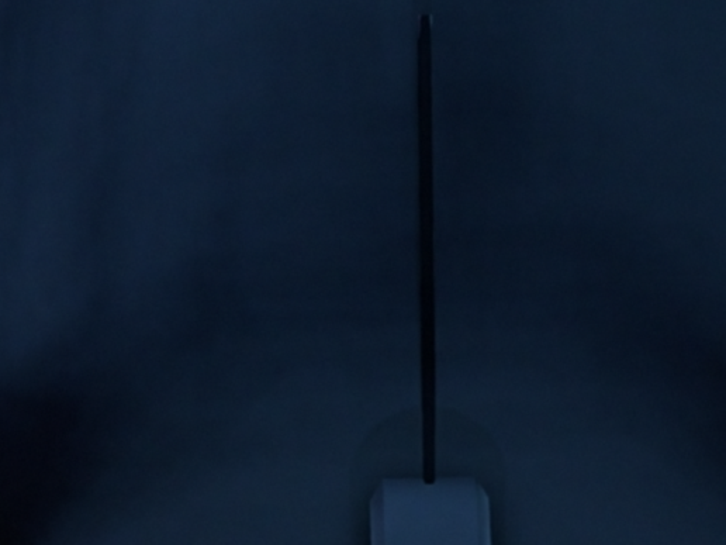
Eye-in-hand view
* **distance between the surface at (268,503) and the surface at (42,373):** 1.4 cm
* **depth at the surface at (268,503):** 6.3 cm
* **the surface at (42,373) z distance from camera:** 6.3 cm
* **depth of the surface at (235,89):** 5.8 cm
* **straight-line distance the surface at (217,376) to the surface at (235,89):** 1.4 cm
